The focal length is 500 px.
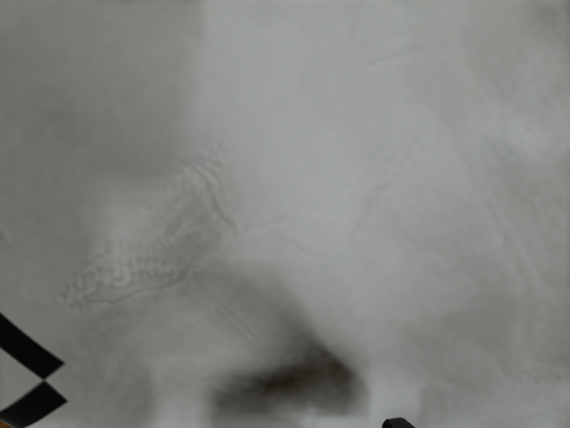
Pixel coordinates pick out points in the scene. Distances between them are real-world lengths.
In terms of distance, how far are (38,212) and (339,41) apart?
60mm

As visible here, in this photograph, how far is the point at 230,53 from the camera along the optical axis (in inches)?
3.28

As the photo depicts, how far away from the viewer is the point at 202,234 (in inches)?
3.55

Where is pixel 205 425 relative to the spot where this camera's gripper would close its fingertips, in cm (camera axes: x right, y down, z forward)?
(-1.6, -0.1, 1.0)

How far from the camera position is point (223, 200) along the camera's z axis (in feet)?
0.292

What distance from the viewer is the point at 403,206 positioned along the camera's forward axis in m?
0.088

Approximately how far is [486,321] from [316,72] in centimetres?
5.4

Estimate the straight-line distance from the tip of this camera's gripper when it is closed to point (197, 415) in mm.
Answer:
20

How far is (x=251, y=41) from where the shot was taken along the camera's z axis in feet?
0.272

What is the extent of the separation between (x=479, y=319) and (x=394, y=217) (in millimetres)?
25

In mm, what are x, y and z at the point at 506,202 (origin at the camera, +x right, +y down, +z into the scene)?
(38, -2, 87)

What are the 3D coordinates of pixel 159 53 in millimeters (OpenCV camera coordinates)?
(-21, -27, 84)

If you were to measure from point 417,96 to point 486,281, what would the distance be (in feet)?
0.114

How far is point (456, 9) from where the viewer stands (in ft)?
0.270

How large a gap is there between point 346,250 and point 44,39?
0.063 meters

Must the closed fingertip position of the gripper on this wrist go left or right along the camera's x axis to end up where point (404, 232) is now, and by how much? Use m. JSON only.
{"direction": "right", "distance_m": 0.022}

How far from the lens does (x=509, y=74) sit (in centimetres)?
8.5

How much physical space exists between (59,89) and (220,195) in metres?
0.032

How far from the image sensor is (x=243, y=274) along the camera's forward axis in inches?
3.63

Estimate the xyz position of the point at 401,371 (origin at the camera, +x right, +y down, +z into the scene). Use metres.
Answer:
(0.023, 0.030, 0.097)

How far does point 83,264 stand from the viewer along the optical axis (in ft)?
0.300
